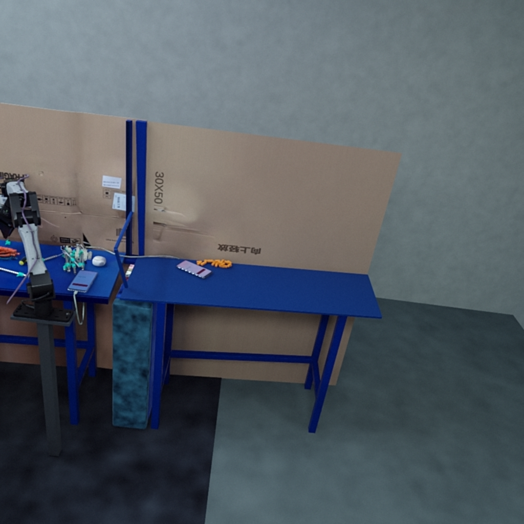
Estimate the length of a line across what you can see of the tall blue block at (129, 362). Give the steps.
Physical span ≈ 16.2 cm
Endpoints: (112, 362), (150, 364)
Span in the image = √((150 - 112)² + (364 - 362)²) = 38 px
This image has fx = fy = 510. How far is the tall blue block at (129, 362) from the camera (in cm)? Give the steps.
Distance from the camera = focal length · physical span / span in the image = 510 · 16.2 / 38 = 217.4 cm
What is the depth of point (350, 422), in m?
2.653
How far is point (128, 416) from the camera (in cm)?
236.9
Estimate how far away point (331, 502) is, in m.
2.225
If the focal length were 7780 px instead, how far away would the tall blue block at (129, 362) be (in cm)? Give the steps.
Distance from the camera = focal length · physical span / span in the image = 7780 · 16.2 / 38 = 3316.7 cm
